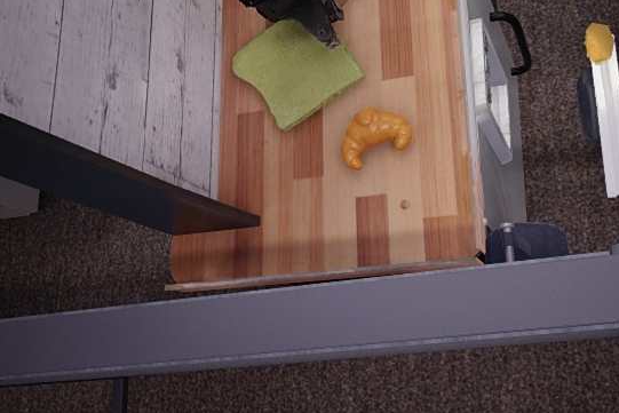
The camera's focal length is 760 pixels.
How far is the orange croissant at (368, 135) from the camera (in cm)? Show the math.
True span: about 6.4 cm
Edge pixels: (341, 148), (406, 119)
Apparent span = sqrt((406 - 341)^2 + (148 - 119)^2) = 71 px
Distance from the camera = focal length * true span / apparent span = 760 * 6.4 / 71 = 68.5 cm
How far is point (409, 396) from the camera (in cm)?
112.5
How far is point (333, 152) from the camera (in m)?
0.69
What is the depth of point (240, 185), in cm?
71.2
